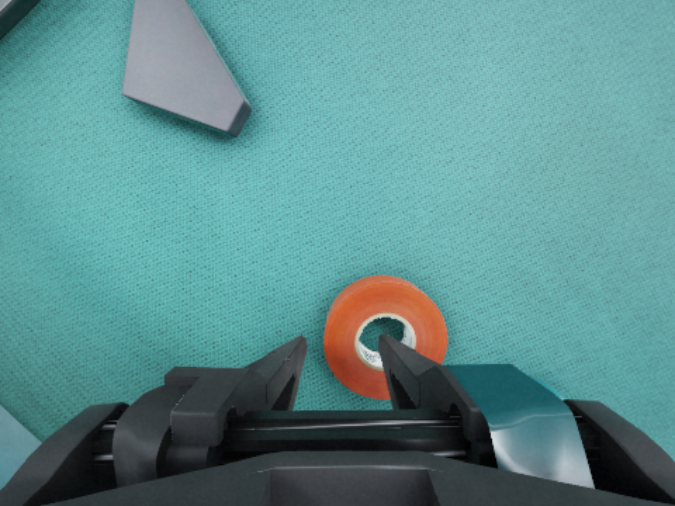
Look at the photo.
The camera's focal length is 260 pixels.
[INFO] depth at point [173, 11]: 13.9 centimetres
[INFO] d_depth(point [85, 381], point [206, 108]): 3.4 centimetres
[INFO] camera-to-orange-red tape at [346, 312] distance: 15.4 centimetres
[INFO] point [463, 359] z-depth: 17.7 centimetres
[INFO] range offset point [18, 170] behind point [9, 14]: 2.5 centimetres
